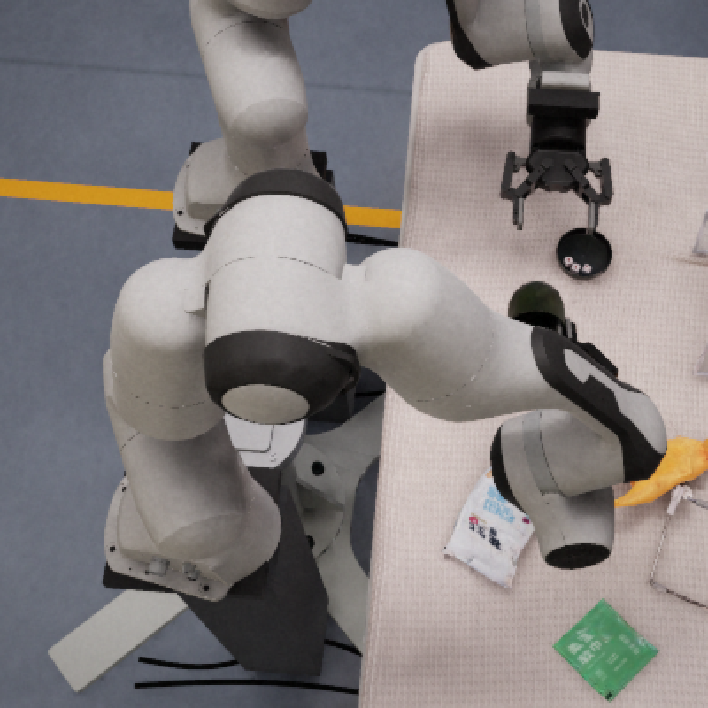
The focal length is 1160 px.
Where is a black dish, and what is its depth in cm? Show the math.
Position in the image: (581, 241)
Edges: (556, 254), (612, 254)
Size in the image = 612 - 556 = 56 px
Actual size ~ 8.2 cm
Depth = focal length * actual size / size in the image = 1160 * 8.2 / 56 = 169.9 cm
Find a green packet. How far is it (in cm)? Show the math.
Position in the image: (600, 662)
Edges: (578, 621), (633, 676)
Size in the image = sqrt((633 - 578)**2 + (676 - 621)**2) = 78 px
Actual size ~ 9.5 cm
Depth = focal length * actual size / size in the image = 1160 * 9.5 / 78 = 141.3 cm
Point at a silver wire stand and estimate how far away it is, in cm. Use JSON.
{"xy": [685, 492], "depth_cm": 149.5}
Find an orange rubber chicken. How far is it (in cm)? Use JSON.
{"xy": [701, 455], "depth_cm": 153.0}
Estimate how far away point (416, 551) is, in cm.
151.8
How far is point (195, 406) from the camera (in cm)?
102.0
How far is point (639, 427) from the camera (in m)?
1.141
